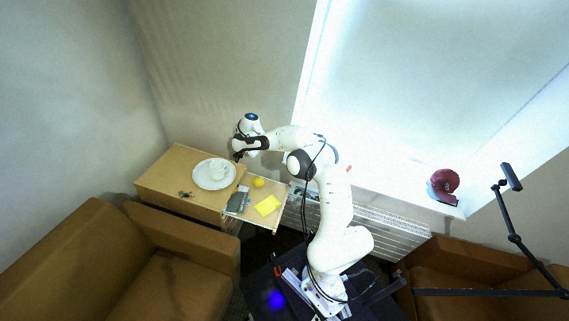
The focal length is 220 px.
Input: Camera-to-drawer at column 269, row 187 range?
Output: 1.46 m
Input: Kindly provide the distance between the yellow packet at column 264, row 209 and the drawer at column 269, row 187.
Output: 0.17 m
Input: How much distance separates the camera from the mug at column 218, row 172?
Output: 1.32 m
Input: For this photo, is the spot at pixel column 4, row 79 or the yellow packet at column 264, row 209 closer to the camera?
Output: the spot at pixel column 4, row 79
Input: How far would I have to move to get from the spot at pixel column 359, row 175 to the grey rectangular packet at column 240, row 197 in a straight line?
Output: 0.83 m
